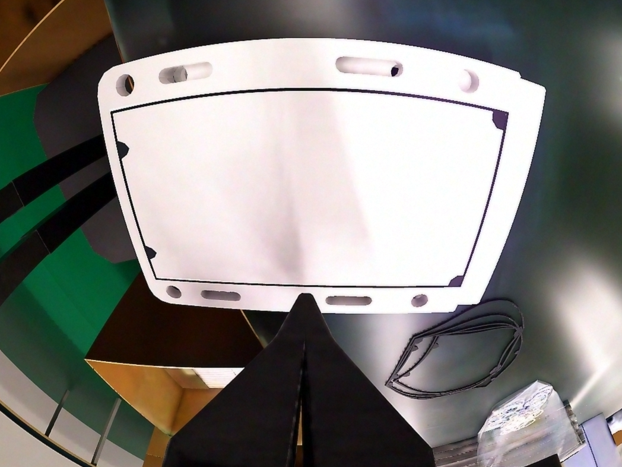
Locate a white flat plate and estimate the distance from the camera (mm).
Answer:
(416,184), 93 mm

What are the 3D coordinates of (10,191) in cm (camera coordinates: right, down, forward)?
(-47.1, -7.5, 28.3)

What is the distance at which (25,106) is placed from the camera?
72.7cm

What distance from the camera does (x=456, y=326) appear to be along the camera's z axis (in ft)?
0.631

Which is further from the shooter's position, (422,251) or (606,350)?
(606,350)

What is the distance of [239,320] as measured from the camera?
56.3 centimetres

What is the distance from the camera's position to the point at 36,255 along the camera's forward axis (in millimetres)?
326

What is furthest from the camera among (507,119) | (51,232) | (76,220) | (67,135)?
(67,135)

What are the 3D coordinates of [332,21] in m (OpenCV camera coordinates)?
(0.009, -0.091, 0.103)

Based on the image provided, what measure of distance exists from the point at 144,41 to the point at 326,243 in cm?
13.0

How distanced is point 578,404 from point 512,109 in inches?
26.17

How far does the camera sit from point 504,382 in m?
0.250

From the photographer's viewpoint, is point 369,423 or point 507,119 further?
point 507,119

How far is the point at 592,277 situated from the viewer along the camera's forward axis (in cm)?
17.0

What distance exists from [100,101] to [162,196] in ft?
0.143

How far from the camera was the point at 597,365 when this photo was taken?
257 mm

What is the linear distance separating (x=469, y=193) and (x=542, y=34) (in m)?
0.109

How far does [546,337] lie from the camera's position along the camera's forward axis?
209 mm
